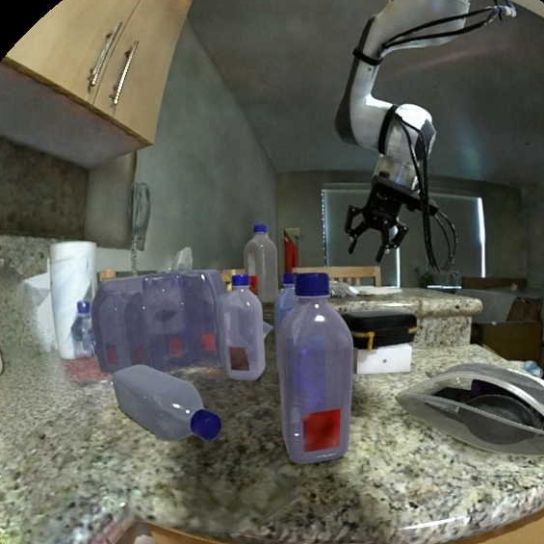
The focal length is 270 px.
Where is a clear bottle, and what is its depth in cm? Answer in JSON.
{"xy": [235, 327], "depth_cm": 42.8}
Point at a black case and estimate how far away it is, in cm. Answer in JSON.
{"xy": [370, 329], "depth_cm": 43.7}
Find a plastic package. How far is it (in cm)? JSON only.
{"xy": [444, 395], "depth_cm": 32.7}
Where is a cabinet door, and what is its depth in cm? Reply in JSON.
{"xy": [127, 77], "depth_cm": 40.9}
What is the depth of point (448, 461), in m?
0.201
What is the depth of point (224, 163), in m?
1.941
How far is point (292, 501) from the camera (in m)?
0.177
